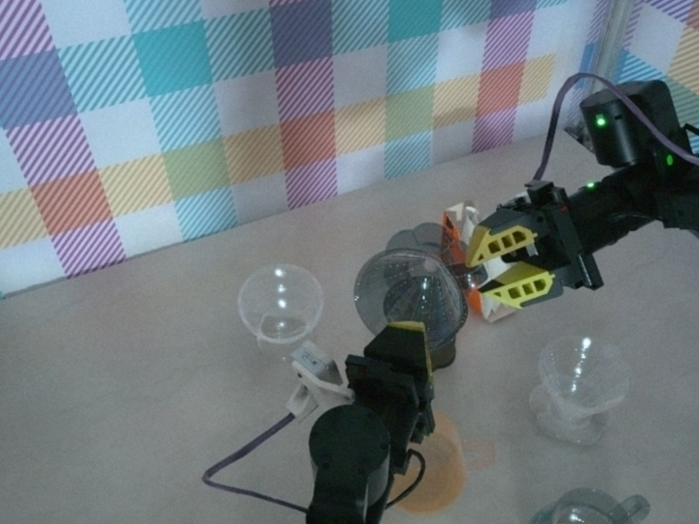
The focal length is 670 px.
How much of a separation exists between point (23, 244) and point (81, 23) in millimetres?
327

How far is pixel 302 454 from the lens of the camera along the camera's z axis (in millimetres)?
787

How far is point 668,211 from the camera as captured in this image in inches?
22.11

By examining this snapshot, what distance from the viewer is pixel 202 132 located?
939mm

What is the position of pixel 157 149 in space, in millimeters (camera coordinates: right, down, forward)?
(-264, -155, 926)

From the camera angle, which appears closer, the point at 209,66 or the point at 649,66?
the point at 209,66

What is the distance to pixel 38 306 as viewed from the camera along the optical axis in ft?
3.118

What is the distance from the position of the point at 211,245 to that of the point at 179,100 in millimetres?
239

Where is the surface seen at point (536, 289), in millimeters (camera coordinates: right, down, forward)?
(167, 25, 596)

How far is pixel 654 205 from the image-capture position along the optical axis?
59.2cm

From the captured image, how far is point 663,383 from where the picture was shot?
85.3cm

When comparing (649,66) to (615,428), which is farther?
(649,66)

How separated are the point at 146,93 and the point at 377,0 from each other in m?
0.337

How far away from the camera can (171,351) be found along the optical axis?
0.893 meters

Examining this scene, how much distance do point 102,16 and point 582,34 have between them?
0.772 metres

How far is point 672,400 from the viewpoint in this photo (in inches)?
32.91

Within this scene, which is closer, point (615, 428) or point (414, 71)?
point (615, 428)

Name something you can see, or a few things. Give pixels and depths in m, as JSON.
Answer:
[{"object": "clear glass vessel", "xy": [290, 310], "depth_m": 0.815}, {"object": "clear dripper", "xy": [568, 374], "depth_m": 0.816}, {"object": "grey dripper", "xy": [399, 297], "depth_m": 0.661}]
